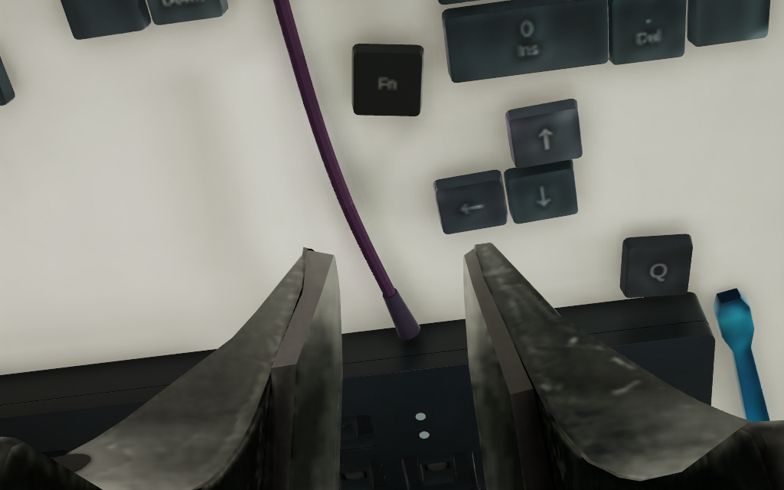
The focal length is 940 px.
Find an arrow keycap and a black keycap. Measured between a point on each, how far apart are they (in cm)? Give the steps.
Arrow keycap: at (485, 208), depth: about 22.3 cm
Black keycap: at (398, 66), depth: about 20.3 cm
Difference in the image plane: about 3.6 cm
Depth difference = 22.3 - 20.3 = 2.0 cm
Distance = sqrt(difference in the image plane^2 + depth difference^2) = sqrt(3.6^2 + 2.0^2) = 4.1 cm
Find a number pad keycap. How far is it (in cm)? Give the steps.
Position in the image: (505, 26)
Edges: (444, 46), (608, 25)
Span in the image = sqrt((608 - 444)^2 + (46 - 25)^2) = 165 px
Actual span: about 3.4 cm
Depth = focal length * actual span / span in the image = 940 * 3.4 / 165 = 19.4 cm
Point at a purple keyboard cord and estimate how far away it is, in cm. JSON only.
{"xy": [321, 138], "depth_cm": 21.4}
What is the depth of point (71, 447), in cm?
25.4
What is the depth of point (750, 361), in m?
0.253
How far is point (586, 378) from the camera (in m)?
0.090
